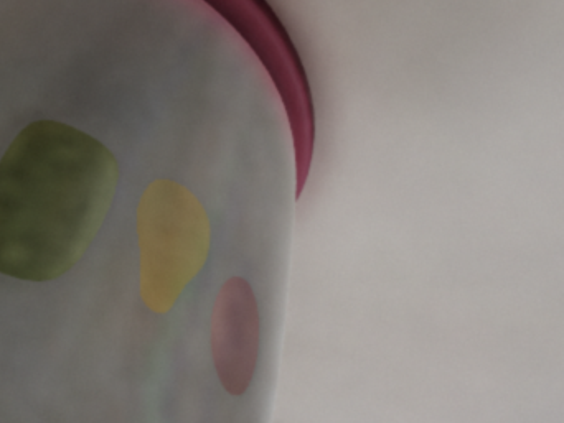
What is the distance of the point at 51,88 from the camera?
9.3 cm

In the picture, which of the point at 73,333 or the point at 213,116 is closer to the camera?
the point at 73,333

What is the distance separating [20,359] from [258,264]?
4.2cm

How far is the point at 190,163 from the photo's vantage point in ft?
0.33

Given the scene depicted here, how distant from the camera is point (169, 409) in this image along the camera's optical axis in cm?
7.8

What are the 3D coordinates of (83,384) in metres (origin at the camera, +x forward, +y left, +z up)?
(0.072, 0.019, -0.017)

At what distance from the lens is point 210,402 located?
3.34 inches

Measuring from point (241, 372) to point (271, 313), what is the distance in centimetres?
1.5

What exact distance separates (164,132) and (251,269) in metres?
0.02

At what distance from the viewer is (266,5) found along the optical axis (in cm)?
12.9

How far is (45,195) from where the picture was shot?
0.269 ft

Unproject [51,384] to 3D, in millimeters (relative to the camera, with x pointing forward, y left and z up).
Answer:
(70, 22, -16)

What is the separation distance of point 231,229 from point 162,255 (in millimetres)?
15

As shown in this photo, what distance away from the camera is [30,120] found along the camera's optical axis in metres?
0.09

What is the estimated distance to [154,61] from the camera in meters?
0.11

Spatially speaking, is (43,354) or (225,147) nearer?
(43,354)

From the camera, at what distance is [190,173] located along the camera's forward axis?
0.10 meters

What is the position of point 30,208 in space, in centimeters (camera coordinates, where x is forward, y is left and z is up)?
(8.0, 2.7, 0.0)
